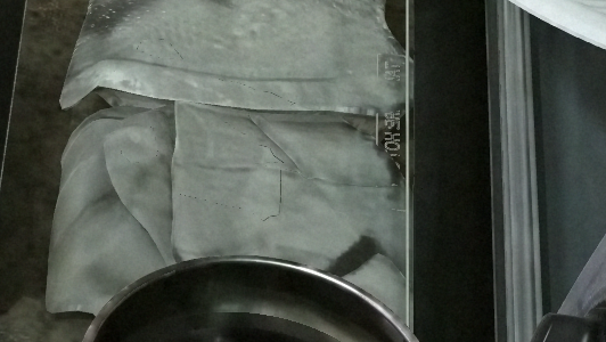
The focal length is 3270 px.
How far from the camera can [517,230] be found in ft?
3.173

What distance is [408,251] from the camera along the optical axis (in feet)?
3.194

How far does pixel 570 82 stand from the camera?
1.048 metres

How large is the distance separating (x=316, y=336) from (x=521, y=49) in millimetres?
296

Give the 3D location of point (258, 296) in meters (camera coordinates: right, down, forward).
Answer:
(-0.010, 0.029, 0.750)

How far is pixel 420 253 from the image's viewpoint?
973 mm

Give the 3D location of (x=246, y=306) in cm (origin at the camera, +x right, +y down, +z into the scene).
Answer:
(-1.3, 3.1, 75.2)

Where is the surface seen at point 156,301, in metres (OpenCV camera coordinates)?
(-0.033, 0.030, 0.741)

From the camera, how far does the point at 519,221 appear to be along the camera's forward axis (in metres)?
0.970

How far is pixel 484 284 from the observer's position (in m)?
0.966

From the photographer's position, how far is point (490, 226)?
3.232 feet

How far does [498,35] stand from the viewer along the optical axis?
1034 millimetres

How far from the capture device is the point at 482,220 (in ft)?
3.237
